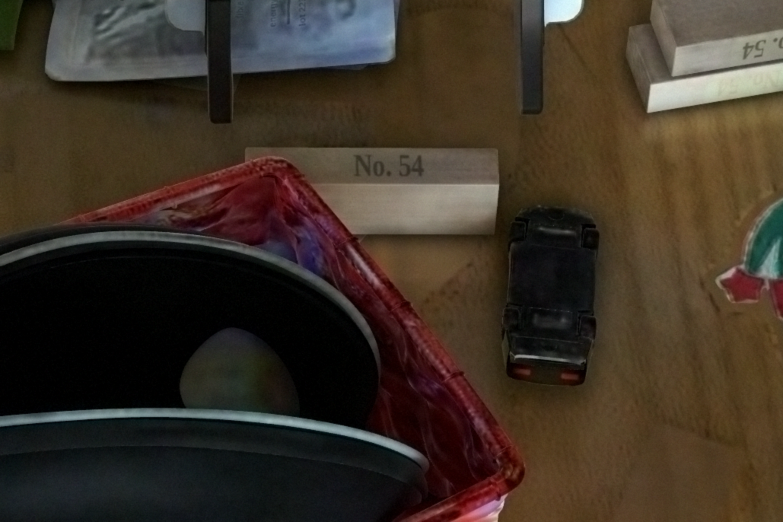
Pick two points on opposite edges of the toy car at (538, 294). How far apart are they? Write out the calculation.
Actual size ≈ 2.6 cm
Endpoints: (507, 292), (594, 298)
Size in pixels = √((594 - 507)² + (298 - 292)²) = 87 px
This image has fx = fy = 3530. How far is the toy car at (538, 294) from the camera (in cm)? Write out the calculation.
Depth = focal length × actual size / size in pixels = 3530 × 2.6 / 87 = 105.5 cm
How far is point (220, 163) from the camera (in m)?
1.086
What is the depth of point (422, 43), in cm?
112.2
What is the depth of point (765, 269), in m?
1.073
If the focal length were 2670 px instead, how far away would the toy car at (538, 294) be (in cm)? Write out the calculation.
Depth = focal length × actual size / size in pixels = 2670 × 2.6 / 87 = 79.8 cm
